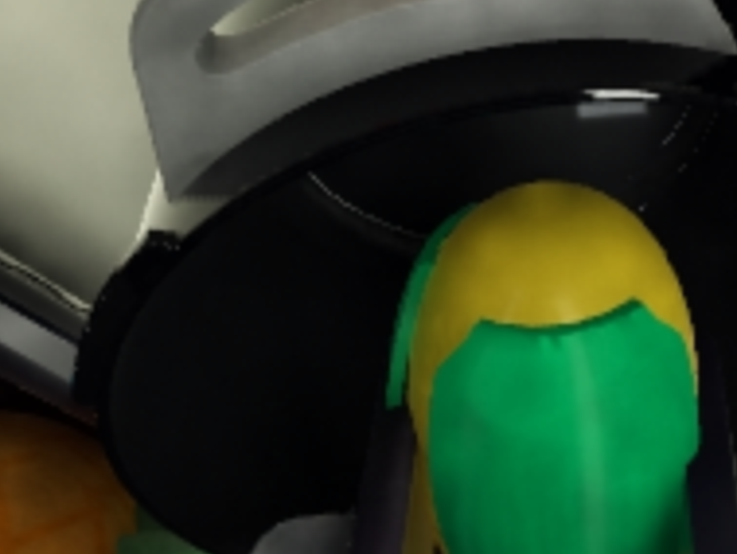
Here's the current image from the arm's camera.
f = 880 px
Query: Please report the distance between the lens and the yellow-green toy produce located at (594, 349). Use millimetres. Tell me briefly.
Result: Roughly 93mm.
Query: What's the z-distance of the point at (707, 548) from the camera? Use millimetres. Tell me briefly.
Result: Depth: 96mm.
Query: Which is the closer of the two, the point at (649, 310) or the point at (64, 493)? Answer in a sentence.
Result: It looks like the point at (649, 310) is nearer.
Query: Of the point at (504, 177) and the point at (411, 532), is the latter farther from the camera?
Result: No
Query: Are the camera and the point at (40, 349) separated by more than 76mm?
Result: Yes
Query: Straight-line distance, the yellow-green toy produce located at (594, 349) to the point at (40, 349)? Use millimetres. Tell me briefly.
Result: Looks like 127mm.
